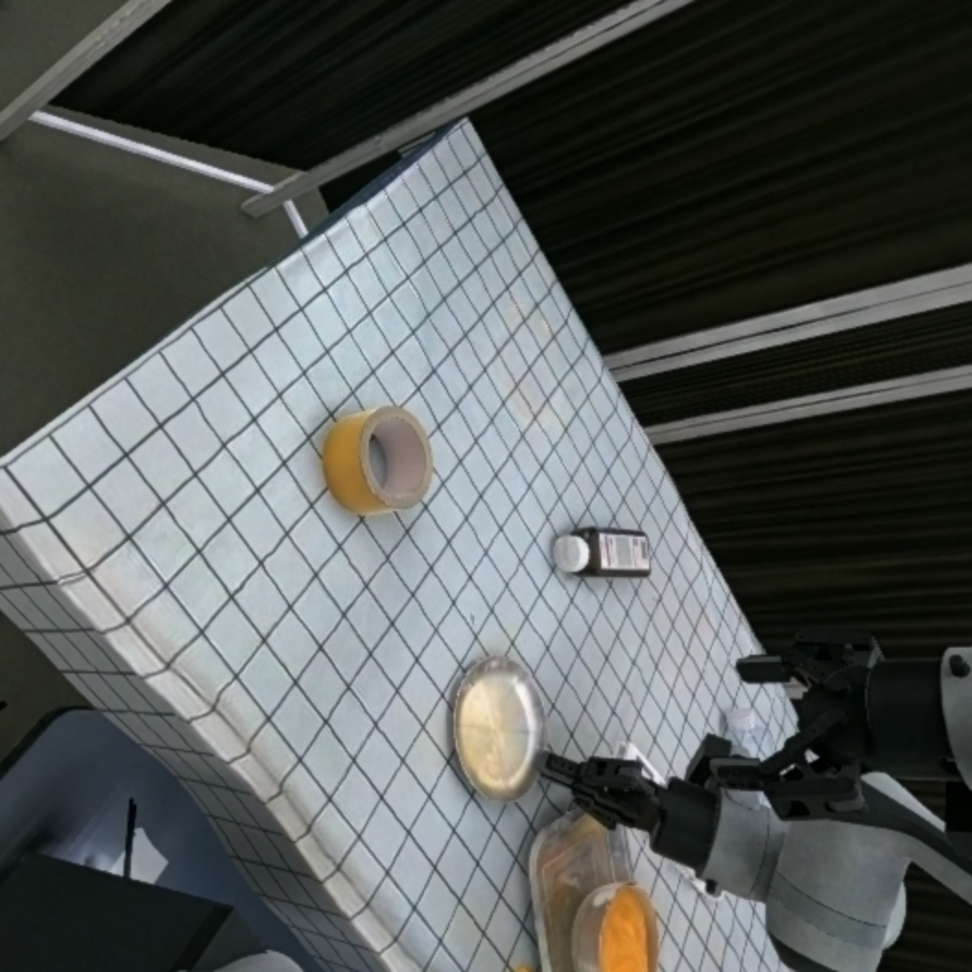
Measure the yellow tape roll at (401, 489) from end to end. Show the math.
Physical span ≈ 10.8 cm
Endpoints: (323, 472), (431, 450)
Span in the image = √((431 - 323)² + (472 - 450)²) = 110 px
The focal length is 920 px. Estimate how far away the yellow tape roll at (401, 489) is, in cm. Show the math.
Depth = focal length × physical span / span in the image = 920 × 10.8 / 110 = 90.3 cm
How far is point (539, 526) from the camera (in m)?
1.067
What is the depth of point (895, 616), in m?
1.659
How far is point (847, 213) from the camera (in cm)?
124.0
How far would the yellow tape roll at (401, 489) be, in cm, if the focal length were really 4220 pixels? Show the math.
Depth = focal length × physical span / span in the image = 4220 × 10.8 / 110 = 414.3 cm
